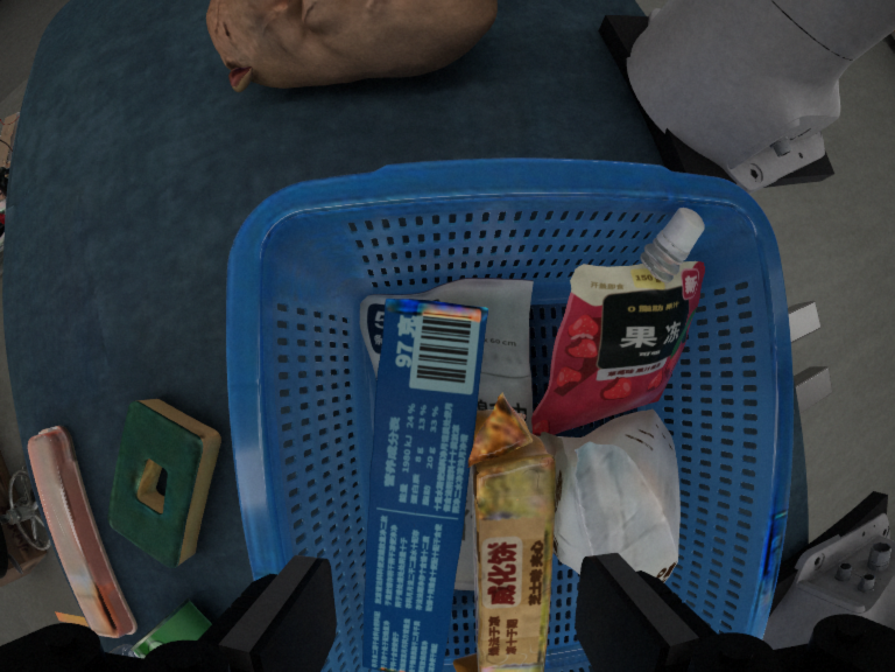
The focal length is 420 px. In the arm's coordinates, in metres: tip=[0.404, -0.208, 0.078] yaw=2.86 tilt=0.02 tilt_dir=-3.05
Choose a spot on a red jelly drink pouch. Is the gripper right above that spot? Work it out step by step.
Red jelly drink pouch: at (612, 330)
Going straight down, the gripper lands at: (447, 475)
Error right in the image ≈ 0.083 m
Error up in the image ≈ 0.067 m
Image right, in the arm's axes = (cos(yaw), sin(yaw)) = (cos(2.86), sin(2.86)) = (-0.961, 0.278)
Image up, in the arm's axes = (-sin(yaw), cos(yaw)) = (-0.278, -0.961)
Move = error right * image right + error up * image up = 0.083 * (-0.961, 0.278) + 0.067 * (-0.278, -0.961) = (-0.098, -0.041) m
Target = tip + move = (0.404, -0.208) + (-0.098, -0.041) = (0.306, -0.249) m
Length of the move = sqrt((-0.098)^2 + (-0.041)^2) = 0.106 m
Lined up (within 0.02 m)? 0.106 >= 0.02, so no
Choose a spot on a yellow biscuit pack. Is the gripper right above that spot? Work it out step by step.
Yellow biscuit pack: at (511, 482)
Going straight down, the gripper lands at: (447, 475)
Error right in the image ≈ 0.029 m
Error up in the image ≈ -0.002 m
Image right, in the arm's axes = (cos(yaw), sin(yaw)) = (cos(2.86), sin(2.86)) = (-0.961, 0.278)
Image up, in the arm's axes = (-sin(yaw), cos(yaw)) = (-0.278, -0.961)
Move = error right * image right + error up * image up = 0.029 * (-0.961, 0.278) + (-0.002) * (-0.278, -0.961) = (-0.027, 0.010) m
Target = tip + move = (0.404, -0.208) + (-0.027, 0.010) = (0.377, -0.198) m
Length of the move = sqrt((-0.027)^2 + 0.010^2) = 0.029 m
Lined up (within 0.02 m)? 0.029 >= 0.02, so no
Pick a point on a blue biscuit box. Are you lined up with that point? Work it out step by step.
Blue biscuit box: at (415, 338)
Going straight down, the gripper lands at: (447, 475)
Error right in the image ≈ -0.014 m
Error up in the image ≈ 0.063 m
Image right, in the arm's axes = (cos(yaw), sin(yaw)) = (cos(2.86), sin(2.86)) = (-0.961, 0.278)
Image up, in the arm's axes = (-sin(yaw), cos(yaw)) = (-0.278, -0.961)
Move = error right * image right + error up * image up = -0.014 * (-0.961, 0.278) + 0.063 * (-0.278, -0.961) = (-0.004, -0.064) m
Target = tip + move = (0.404, -0.208) + (-0.004, -0.064) = (0.400, -0.272) m
Length of the move = sqrt((-0.004)^2 + (-0.064)^2) = 0.064 m
Lined up (within 0.02 m)? 0.064 >= 0.02, so no
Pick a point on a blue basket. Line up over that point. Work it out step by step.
Blue basket: at (290, 263)
Going straight down, the gripper lands at: (447, 475)
Error right in the image ≈ -0.072 m
Error up in the image ≈ 0.097 m
Image right, in the arm's axes = (cos(yaw), sin(yaw)) = (cos(2.86), sin(2.86)) = (-0.961, 0.278)
Image up, in the arm's axes = (-sin(yaw), cos(yaw)) = (-0.278, -0.961)
Move = error right * image right + error up * image up = -0.072 * (-0.961, 0.278) + 0.097 * (-0.278, -0.961) = (0.042, -0.113) m
Target = tip + move = (0.404, -0.208) + (0.042, -0.113) = (0.446, -0.321) m
Length of the move = sqrt(0.042^2 + (-0.113)^2) = 0.121 m
Lined up already (within 0.02 m)? 0.121 >= 0.02, so no
